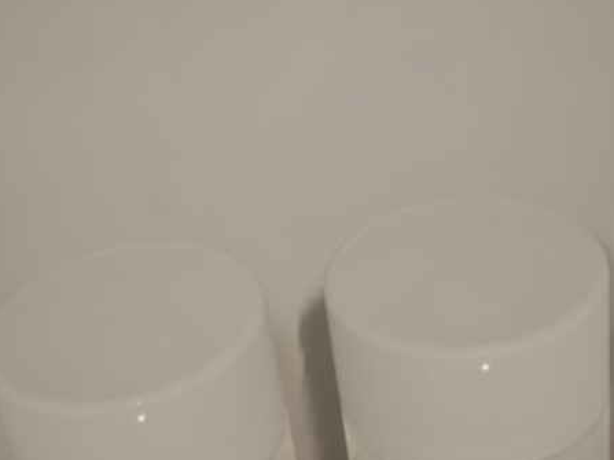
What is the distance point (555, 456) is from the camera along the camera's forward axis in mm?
193

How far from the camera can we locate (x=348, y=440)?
0.21 m

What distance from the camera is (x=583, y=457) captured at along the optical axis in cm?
19.7

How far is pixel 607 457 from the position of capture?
8.21 inches
